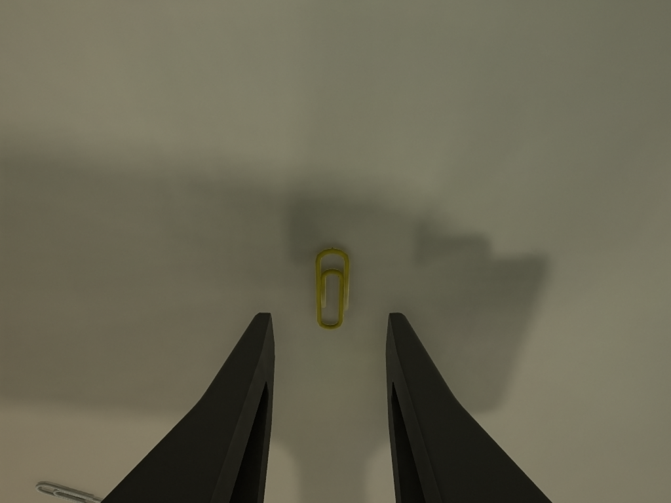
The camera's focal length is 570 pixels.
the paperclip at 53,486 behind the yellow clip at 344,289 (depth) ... 0.075 m
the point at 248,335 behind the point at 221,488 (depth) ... 0.035 m
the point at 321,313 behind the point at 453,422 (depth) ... 0.059 m
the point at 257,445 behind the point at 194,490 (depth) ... 0.040 m
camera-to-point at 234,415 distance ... 0.091 m
